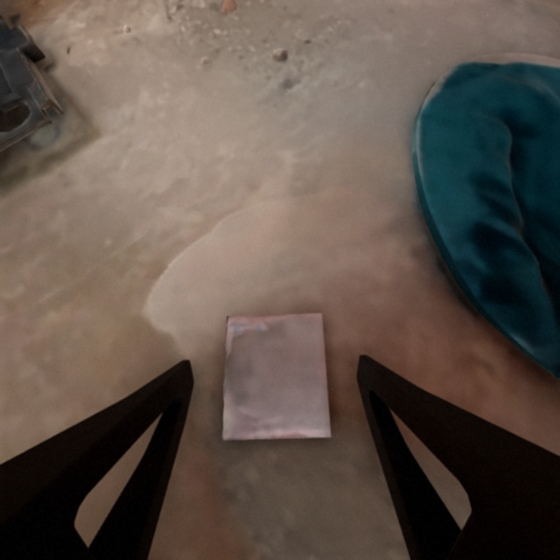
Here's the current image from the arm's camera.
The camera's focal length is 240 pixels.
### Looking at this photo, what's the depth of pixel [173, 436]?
90 millimeters

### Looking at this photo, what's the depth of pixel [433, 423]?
60 millimeters

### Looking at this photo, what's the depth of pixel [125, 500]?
76 millimeters

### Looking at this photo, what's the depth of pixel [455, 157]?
128 millimeters

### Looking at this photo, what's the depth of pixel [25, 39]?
155 millimeters

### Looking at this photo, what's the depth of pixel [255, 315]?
127 millimeters

